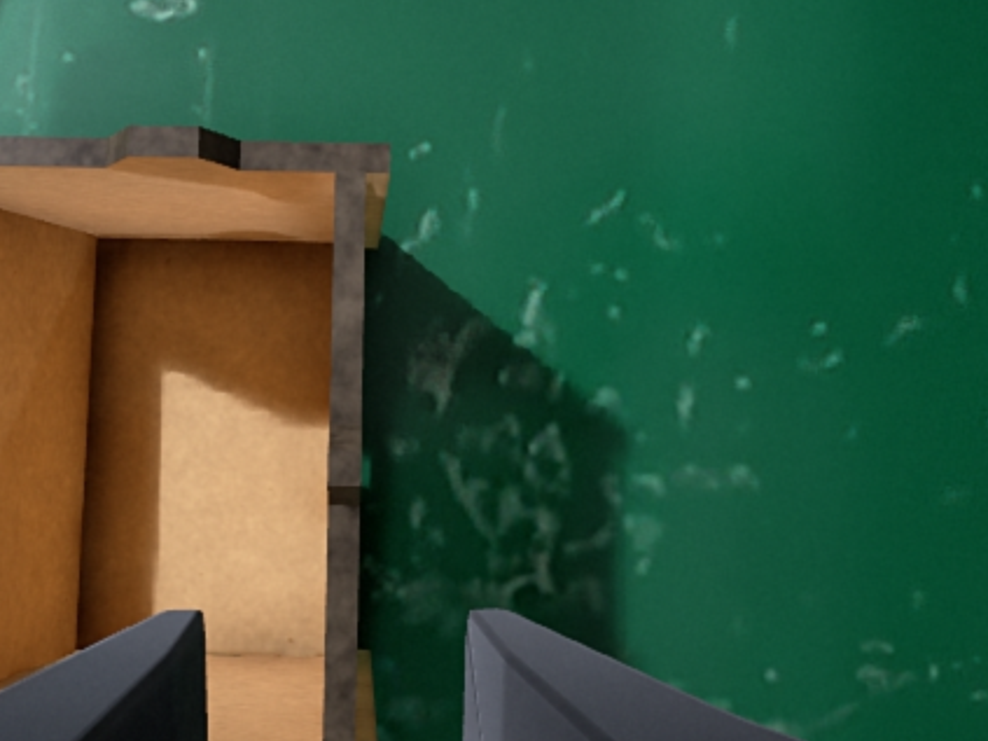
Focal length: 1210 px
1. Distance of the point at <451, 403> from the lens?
About 16.5 cm.
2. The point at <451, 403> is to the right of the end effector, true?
Yes
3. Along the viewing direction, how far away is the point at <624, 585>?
I'd estimate 16.1 cm.
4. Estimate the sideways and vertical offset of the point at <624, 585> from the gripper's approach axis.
You'd move 3.9 cm right and 3.1 cm down.
